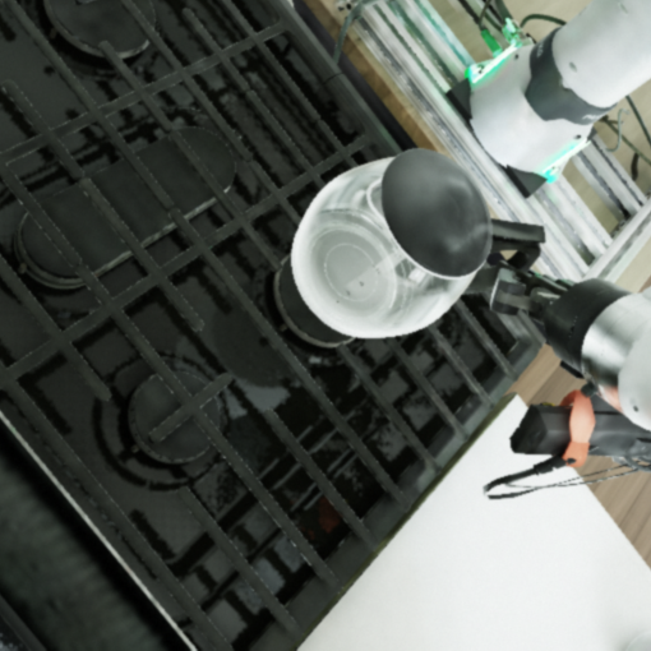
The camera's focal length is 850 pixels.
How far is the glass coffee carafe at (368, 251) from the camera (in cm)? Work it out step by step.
Real size ~ 14.4 cm
Opposite edges: (316, 195), (433, 320)
Size in pixels = sqrt((433 - 316)**2 + (320 - 195)**2) = 171 px
Depth = focal length * real size / size in pixels = 850 * 14.4 / 171 = 71.6 cm
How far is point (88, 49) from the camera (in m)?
0.811
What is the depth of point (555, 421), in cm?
64.0
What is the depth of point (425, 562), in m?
0.796
